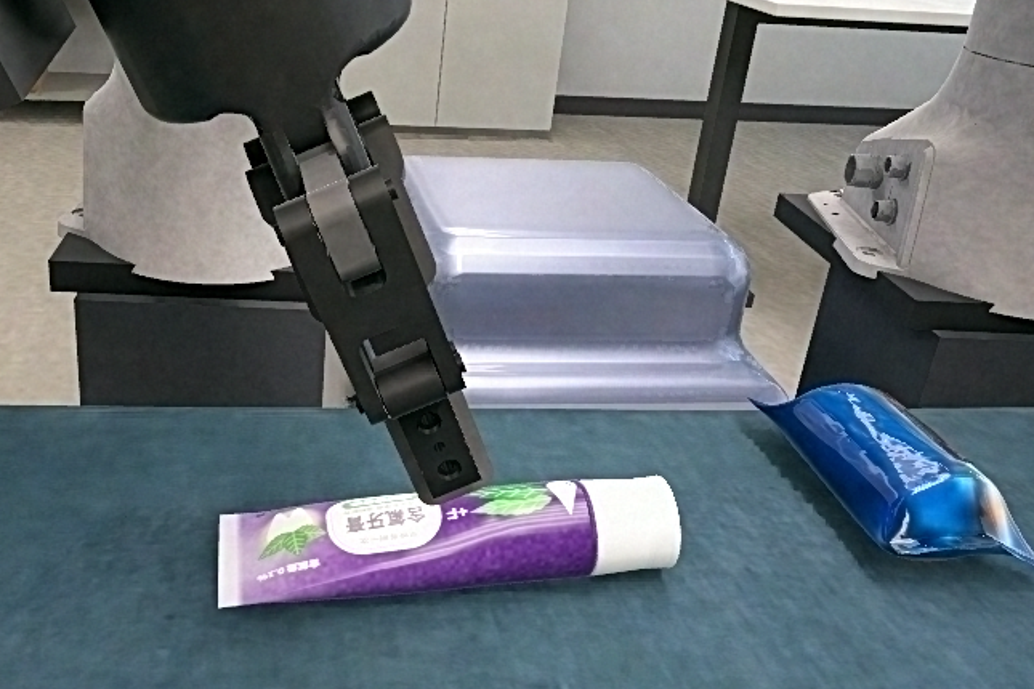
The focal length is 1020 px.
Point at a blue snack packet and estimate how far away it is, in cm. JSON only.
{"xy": [956, 510], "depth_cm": 37.5}
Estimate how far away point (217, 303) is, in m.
0.57
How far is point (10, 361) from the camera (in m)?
2.03
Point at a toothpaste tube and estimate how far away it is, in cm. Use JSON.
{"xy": [489, 553], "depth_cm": 34.9}
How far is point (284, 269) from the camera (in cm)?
57.4
